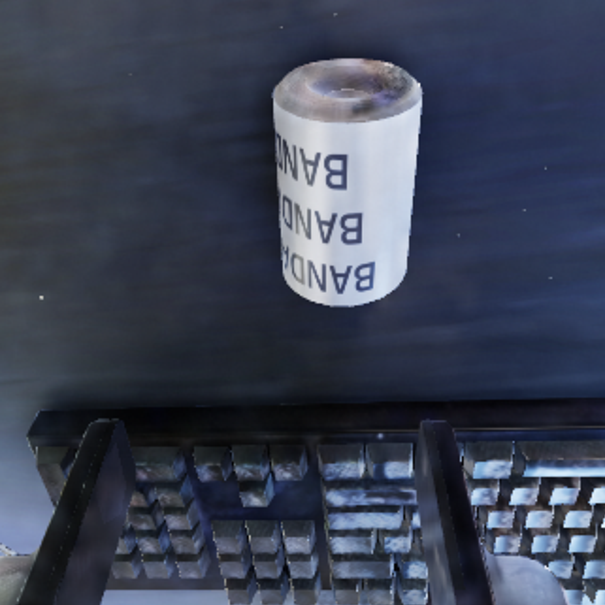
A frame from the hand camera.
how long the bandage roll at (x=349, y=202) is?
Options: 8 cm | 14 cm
8 cm
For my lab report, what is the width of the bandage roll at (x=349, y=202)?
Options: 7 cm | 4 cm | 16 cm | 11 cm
4 cm
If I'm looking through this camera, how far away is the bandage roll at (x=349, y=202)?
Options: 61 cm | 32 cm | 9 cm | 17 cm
17 cm
